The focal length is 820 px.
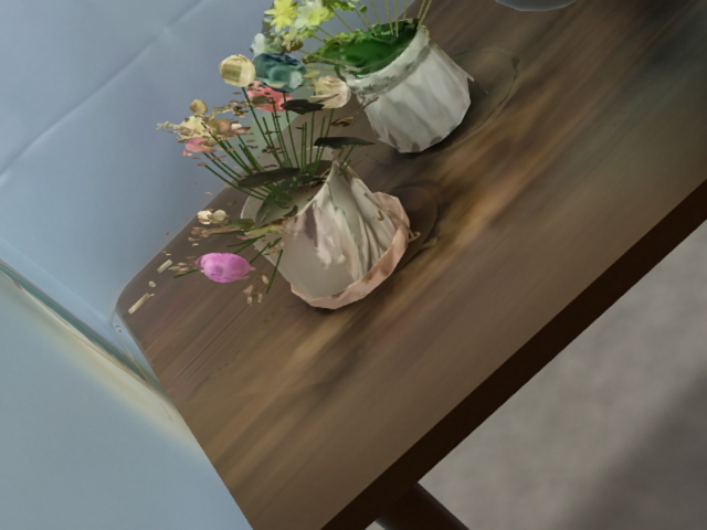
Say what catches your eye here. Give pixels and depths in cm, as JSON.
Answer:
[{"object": "pink saucer", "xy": [356, 289], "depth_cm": 60.3}, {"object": "white pot", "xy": [422, 118], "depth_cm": 67.5}]

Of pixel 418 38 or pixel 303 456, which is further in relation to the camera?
pixel 418 38

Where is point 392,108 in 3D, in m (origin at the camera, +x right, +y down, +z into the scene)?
(0.032, -0.130, 0.676)

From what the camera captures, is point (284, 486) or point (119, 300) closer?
point (284, 486)

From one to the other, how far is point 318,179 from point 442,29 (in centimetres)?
33.6

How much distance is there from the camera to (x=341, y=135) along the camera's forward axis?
32.04 inches

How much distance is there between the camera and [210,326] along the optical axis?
2.367ft

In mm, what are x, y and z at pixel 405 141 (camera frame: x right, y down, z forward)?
(45, -105, 695)

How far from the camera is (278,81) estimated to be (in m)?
0.58

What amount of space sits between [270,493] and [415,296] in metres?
0.17

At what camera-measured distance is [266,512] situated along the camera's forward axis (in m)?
0.52

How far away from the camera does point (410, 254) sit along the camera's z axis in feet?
2.01

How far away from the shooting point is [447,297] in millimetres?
553

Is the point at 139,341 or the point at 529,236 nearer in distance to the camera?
the point at 529,236

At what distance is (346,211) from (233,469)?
19.9cm

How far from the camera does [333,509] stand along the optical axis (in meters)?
0.49

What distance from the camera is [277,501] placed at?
20.56 inches

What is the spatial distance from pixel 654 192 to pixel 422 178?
0.21 metres
